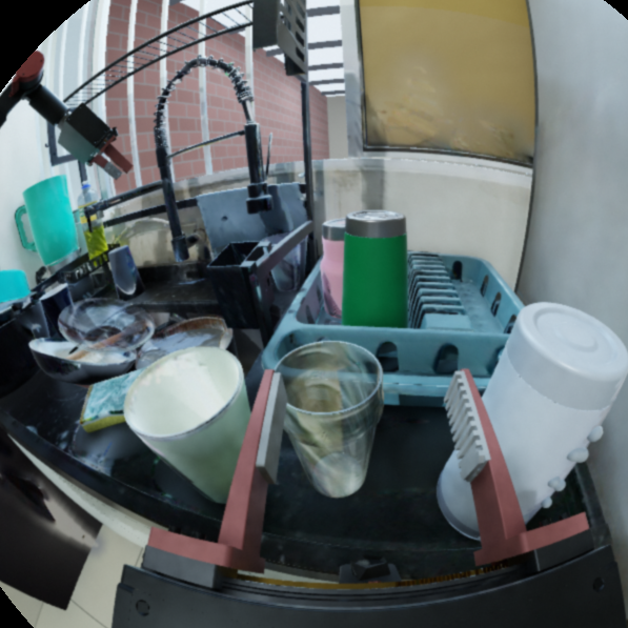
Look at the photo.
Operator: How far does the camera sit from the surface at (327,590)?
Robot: 49 millimeters
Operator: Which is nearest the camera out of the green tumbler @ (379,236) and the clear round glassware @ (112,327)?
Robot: The green tumbler
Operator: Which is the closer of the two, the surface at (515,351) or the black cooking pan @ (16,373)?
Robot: The surface at (515,351)
